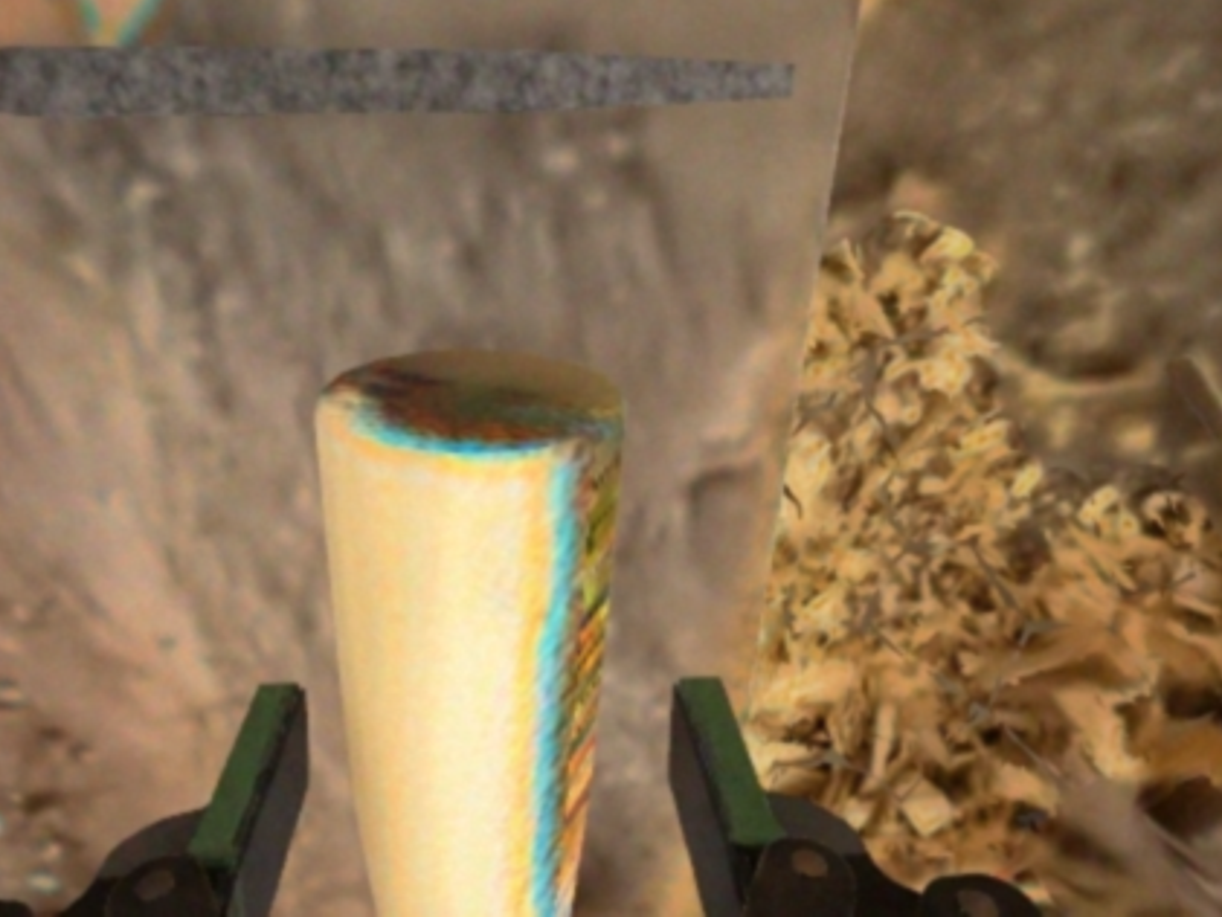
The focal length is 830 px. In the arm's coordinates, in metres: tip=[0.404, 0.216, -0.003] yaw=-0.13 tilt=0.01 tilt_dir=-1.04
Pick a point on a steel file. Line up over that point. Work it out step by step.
Steel file: pixel (71, 82)
Spot straight below the gripper: (491, 640)
Offset right in the picture ≈ -0.064 m
Offset up in the picture ≈ 0.109 m
Picture right, in the arm's axes = (cos(yaw), sin(yaw)) = (cos(-0.13), sin(-0.13)) = (0.992, -0.130)
Picture up, in the arm's axes = (-sin(yaw), cos(yaw)) = (0.130, 0.992)
Move = offset right × picture right + offset up × picture up = -0.064 × (0.992, -0.130) + 0.109 × (0.130, 0.992) = (-0.049, 0.116) m
Goal = tip + move = (0.404, 0.216) + (-0.049, 0.116) = (0.355, 0.332) m
Distance to move = √((-0.049)² + 0.116²) = 0.126 m
Already lined up (within 0.02 m)? 0.126 ≥ 0.02, so no
